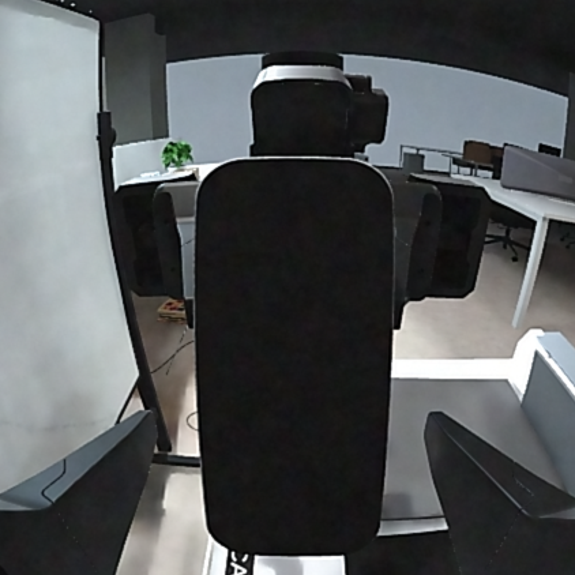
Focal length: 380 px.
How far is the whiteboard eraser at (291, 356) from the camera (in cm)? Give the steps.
Physical size ≈ 5.5 cm
Opposite edges: (194, 356), (392, 356)
Size in pixels = 392 - 194 = 198 px
Distance = focal length × physical size / size in pixels = 380 × 5.5 / 198 = 10.6 cm
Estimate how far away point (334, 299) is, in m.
0.102
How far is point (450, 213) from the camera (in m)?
0.182
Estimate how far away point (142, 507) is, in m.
1.098
